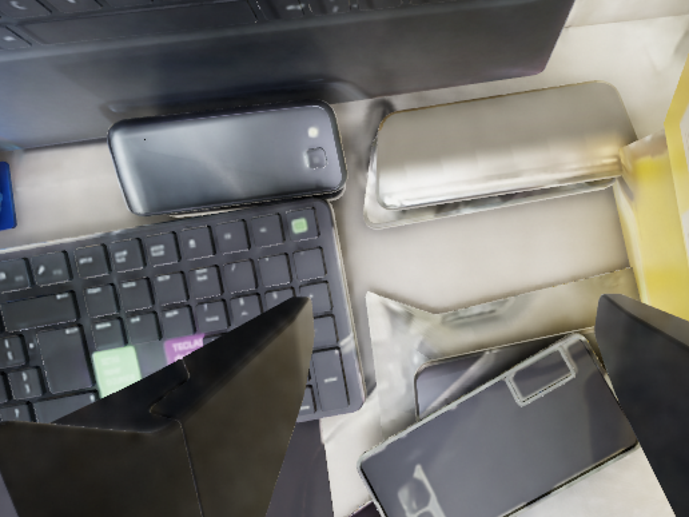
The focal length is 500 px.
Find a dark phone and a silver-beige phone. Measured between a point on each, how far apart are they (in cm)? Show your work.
Dark phone: at (155, 167), depth ≈ 27.7 cm
Silver-beige phone: at (441, 140), depth ≈ 28.7 cm
Offset across the image ≈ 16.0 cm
Depth offset = 28.7 − 27.7 = 1.0 cm
Distance = √(offset across the image² + depth offset²) = √(16.0² + 1.0²) = 16.0 cm
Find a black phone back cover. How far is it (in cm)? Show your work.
Pixel: (481, 457)
Opposite edges: (465, 394), (528, 508)
Span in the image = √((528 − 465)² + (508 − 394)²) = 130 px
Real span ≈ 6.8 cm
Distance = focal length × real span / span in the image = 500 × 6.8 / 130 = 26.2 cm
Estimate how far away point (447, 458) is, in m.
0.272
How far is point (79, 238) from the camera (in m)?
0.272
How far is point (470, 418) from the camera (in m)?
0.273
